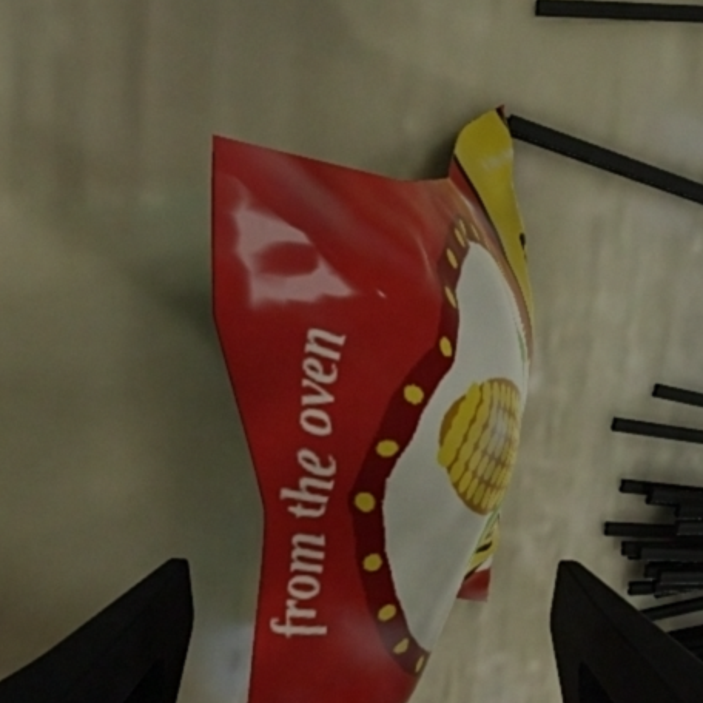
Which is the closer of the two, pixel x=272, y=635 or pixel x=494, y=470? Pixel x=272, y=635.
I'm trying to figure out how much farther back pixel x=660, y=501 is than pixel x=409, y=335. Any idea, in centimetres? Approximately 12.7 cm.
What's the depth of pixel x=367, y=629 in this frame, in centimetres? Approximately 8.5 cm.
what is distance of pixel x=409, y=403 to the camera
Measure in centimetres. Approximately 8.1 cm.
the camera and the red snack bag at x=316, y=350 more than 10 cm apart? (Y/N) N.
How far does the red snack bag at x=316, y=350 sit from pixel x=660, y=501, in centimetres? Approximately 17.3 cm.
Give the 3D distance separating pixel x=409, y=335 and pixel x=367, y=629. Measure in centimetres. Approximately 3.9 cm.
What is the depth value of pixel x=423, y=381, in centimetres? Approximately 8.2 cm.
